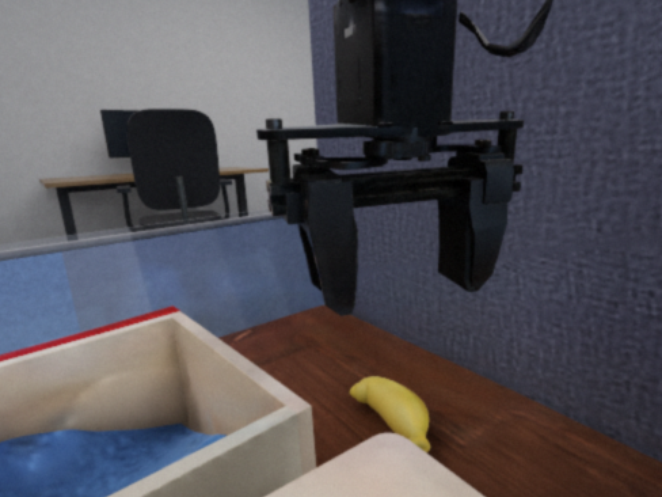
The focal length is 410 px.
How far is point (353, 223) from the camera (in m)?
0.136
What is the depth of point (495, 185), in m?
0.150
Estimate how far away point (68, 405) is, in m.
0.178
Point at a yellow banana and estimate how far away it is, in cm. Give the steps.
Location: (413, 412)
Endpoints: (386, 423), (412, 392)
Size in pixels = sqrt((412 - 386)^2 + (423 - 392)^2) = 40 px
True size ≈ 2.3 cm
Distance = focal length * true size / size in pixels = 410 * 2.3 / 40 = 23.6 cm
